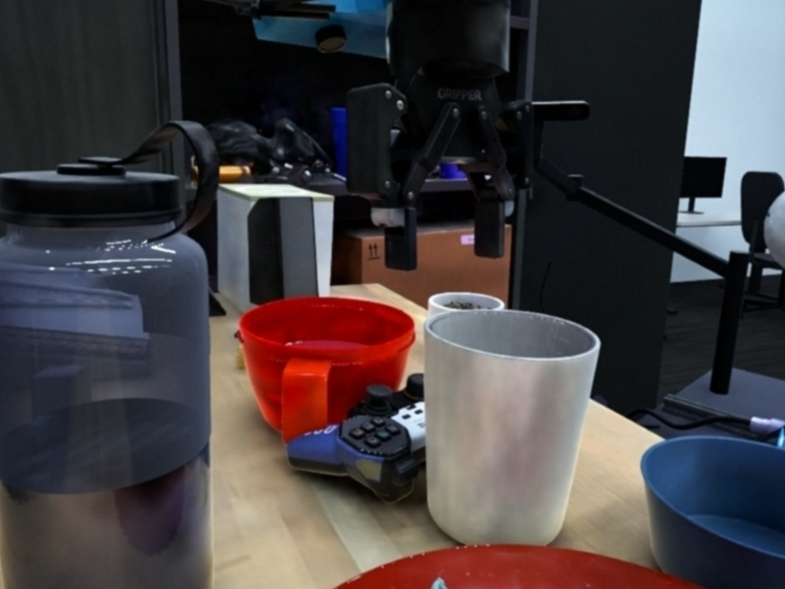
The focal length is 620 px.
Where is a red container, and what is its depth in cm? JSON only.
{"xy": [334, 337], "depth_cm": 56.7}
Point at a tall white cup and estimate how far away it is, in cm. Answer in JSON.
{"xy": [488, 467], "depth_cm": 32.9}
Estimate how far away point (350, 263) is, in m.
1.41
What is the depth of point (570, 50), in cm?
156.0
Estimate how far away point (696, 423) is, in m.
0.91
